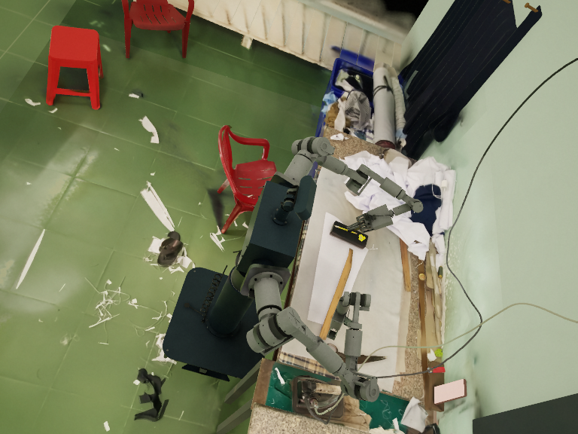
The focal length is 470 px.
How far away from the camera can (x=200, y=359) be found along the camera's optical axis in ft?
7.788

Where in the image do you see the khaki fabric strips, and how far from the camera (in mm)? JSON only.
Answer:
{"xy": [434, 280], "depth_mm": 2289}

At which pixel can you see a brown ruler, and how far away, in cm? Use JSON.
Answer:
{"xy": [421, 298], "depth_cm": 224.5}

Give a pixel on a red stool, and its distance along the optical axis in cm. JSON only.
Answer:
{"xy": [89, 57], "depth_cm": 292.8}

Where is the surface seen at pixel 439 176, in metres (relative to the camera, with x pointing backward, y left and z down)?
(-2.520, -0.809, -0.217)

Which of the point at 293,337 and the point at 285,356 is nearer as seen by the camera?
the point at 293,337

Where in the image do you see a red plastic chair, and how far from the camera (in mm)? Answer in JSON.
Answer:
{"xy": [234, 174], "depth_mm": 2953}

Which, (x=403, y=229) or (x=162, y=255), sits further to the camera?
(x=162, y=255)

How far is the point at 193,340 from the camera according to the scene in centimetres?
241.4

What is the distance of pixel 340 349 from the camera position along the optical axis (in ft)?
6.510

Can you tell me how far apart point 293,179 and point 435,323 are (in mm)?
1020

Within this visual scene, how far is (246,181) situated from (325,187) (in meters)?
0.726

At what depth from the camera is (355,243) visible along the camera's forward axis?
2.257 meters

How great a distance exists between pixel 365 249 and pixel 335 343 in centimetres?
51.5

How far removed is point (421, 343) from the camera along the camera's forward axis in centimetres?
211.9

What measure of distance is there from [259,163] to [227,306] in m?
1.169

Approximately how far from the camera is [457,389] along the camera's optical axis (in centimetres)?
189.3

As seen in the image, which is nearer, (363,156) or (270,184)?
(270,184)

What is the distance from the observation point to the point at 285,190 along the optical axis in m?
1.694

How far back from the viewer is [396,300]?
2.197 meters

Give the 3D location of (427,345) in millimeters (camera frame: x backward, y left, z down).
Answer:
(-2128, -632, 584)
